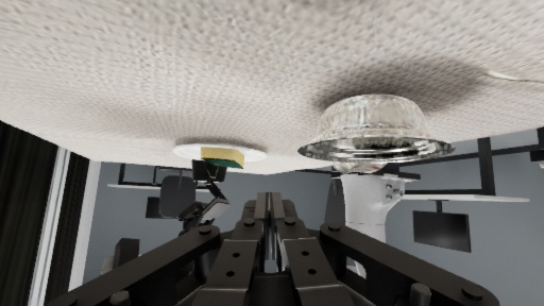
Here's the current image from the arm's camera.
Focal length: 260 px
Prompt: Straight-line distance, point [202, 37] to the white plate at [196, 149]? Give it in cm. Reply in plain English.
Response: As the crow flies, point [202, 37] to the white plate at [196, 149] is 38.1 centimeters.

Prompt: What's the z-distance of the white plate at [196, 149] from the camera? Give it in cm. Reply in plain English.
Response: The white plate at [196, 149] is at a depth of 51.7 centimeters.

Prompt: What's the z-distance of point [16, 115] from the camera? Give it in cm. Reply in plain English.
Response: From the lens, point [16, 115] is about 33.4 centimeters away.

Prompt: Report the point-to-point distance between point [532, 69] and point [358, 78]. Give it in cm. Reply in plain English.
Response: The Euclidean distance from point [532, 69] to point [358, 78] measures 11.0 centimeters.

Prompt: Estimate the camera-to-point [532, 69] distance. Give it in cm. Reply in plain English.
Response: The camera is separated from point [532, 69] by 17.4 centimeters.

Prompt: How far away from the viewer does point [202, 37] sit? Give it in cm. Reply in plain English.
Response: The camera is separated from point [202, 37] by 15.6 centimeters.

